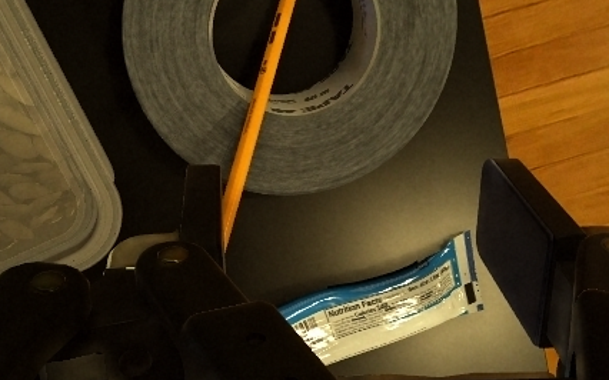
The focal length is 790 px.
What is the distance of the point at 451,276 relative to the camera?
1.507 ft

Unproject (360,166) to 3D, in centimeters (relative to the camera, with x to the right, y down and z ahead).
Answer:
(2.7, -1.2, 38.5)

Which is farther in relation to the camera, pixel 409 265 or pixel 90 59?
pixel 409 265

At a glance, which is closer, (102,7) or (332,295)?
(102,7)

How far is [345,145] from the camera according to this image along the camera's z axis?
379 mm

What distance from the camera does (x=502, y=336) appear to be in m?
0.485

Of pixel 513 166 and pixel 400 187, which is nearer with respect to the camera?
pixel 513 166

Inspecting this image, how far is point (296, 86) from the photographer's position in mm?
417

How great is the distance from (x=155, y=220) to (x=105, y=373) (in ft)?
1.021

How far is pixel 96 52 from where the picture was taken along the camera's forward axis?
39.3cm

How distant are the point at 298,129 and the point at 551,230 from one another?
24.2 centimetres

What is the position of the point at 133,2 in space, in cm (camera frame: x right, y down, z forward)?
(-7.6, -8.4, 34.4)

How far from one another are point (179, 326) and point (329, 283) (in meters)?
0.356

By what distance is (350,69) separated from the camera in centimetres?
39.1

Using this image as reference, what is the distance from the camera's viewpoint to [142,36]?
0.349m

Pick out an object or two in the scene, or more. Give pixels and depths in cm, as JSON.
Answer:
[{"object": "white blue snack wrapper", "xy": [439, 293], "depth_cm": 45.3}, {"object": "pencil", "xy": [246, 147], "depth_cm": 35.4}]

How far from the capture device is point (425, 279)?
449 millimetres
